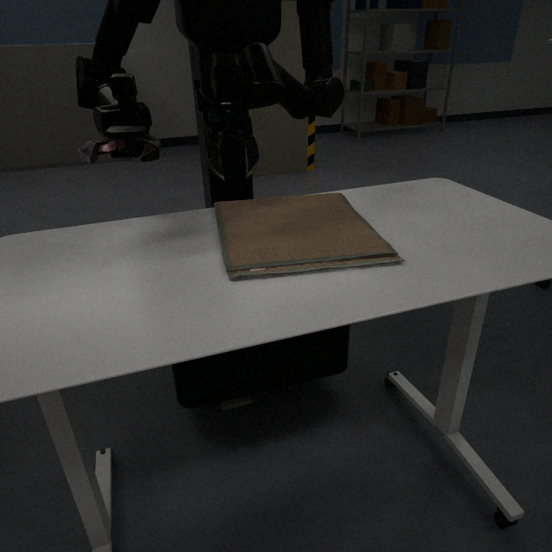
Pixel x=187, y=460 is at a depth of 4.7 feet.
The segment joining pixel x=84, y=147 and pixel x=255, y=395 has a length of 3.5 feet.
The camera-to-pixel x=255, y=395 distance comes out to 5.5 feet.
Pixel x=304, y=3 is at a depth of 3.9 feet.
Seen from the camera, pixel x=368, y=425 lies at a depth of 5.0 feet.
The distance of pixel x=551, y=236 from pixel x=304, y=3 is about 2.8 feet.
